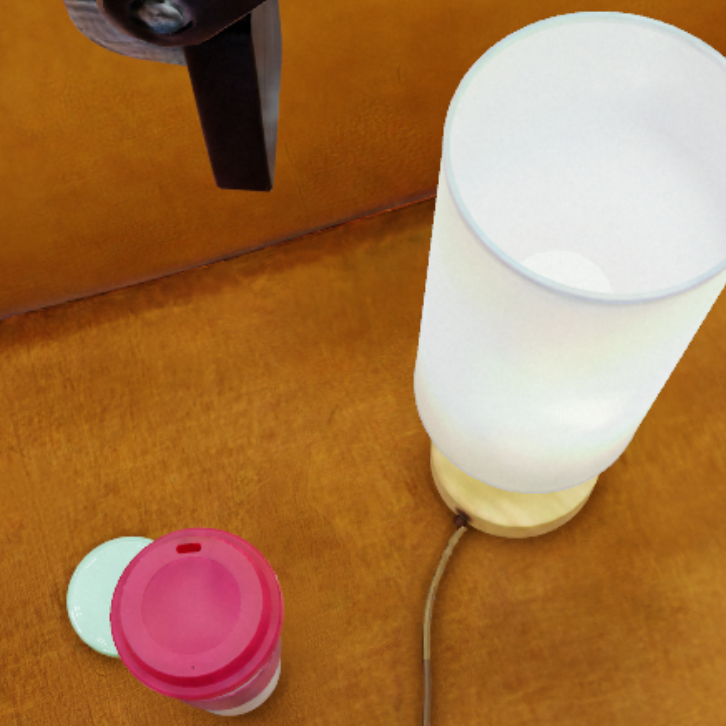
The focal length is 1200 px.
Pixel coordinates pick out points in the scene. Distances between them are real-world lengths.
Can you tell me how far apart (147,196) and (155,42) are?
72.9 centimetres

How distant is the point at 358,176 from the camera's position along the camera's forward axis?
2.874 ft

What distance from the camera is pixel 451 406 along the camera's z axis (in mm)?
658

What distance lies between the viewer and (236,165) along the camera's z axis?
14.7 centimetres

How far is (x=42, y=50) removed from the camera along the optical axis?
75.0 centimetres

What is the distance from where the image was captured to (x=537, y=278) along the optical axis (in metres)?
0.49

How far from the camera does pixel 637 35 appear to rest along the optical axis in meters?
0.55

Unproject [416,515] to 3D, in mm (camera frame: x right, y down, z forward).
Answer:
(38, 109, 848)

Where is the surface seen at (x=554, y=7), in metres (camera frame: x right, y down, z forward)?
(0.127, -0.234, 0.816)

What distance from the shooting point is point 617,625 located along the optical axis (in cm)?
81.1

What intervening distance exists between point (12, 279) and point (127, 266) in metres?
0.08

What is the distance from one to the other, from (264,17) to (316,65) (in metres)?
0.68

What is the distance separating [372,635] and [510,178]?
336 mm

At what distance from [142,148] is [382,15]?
17.8 centimetres

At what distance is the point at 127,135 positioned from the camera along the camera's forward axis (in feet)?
2.60

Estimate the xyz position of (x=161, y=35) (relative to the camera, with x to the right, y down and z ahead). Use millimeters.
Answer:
(-19, -30, 116)

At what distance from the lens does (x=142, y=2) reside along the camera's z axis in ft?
0.36
